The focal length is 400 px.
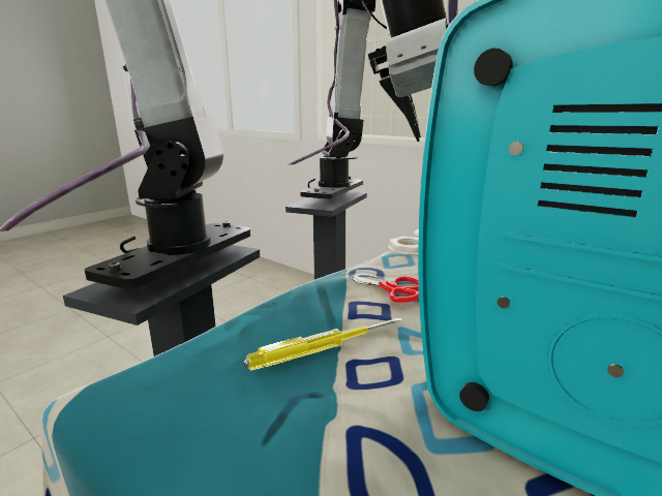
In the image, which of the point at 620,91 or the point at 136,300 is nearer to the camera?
the point at 620,91

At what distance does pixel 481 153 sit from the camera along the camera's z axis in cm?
19.0

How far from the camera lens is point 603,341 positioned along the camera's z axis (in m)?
0.18

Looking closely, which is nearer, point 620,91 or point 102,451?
point 620,91

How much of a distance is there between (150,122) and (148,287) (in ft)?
0.57

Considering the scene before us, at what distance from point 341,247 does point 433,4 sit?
590 mm

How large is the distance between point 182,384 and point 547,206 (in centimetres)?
25.6

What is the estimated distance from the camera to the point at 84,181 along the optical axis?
1.018ft

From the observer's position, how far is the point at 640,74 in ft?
0.48

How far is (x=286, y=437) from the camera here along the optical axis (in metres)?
0.23

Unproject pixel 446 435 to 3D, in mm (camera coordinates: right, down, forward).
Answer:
(68, 110, 234)

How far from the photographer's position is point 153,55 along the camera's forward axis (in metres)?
0.39

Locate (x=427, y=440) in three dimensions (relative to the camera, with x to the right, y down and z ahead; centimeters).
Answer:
(5.6, 11.1, 23.0)

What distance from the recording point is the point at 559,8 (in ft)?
0.52

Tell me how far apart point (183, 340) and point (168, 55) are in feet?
1.02

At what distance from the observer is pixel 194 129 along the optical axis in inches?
15.61

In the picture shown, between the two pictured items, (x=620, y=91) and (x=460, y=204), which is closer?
(x=620, y=91)
